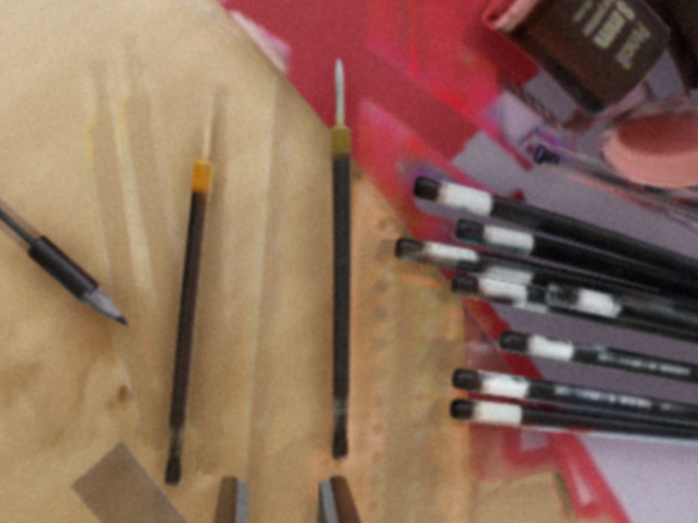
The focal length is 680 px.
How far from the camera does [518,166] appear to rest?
21.6 centimetres

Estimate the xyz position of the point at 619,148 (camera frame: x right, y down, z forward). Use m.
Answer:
(0.084, -0.036, 0.199)

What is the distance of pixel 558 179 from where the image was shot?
0.218m

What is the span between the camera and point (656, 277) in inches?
8.45

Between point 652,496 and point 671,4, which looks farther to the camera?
point 652,496

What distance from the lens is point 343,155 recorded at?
20.2cm

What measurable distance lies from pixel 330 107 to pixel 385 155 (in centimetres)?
2.3

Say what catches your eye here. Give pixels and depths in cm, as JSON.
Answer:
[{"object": "dark cylindrical container", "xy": [549, 21], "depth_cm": 18.0}, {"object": "black pencil", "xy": [573, 255], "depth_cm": 21.1}, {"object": "thin dark rod", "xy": [201, 170], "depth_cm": 20.3}]

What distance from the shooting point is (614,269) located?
213mm

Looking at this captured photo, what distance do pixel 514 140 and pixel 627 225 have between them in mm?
50

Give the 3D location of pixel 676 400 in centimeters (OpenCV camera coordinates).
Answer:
(12.3, 4.7, 22.9)

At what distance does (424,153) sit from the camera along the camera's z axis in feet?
0.697

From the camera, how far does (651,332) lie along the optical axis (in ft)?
0.723

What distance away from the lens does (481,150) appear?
8.44 inches

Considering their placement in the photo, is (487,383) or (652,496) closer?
(487,383)

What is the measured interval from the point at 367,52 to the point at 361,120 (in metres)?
0.022

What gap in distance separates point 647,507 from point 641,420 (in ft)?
0.140
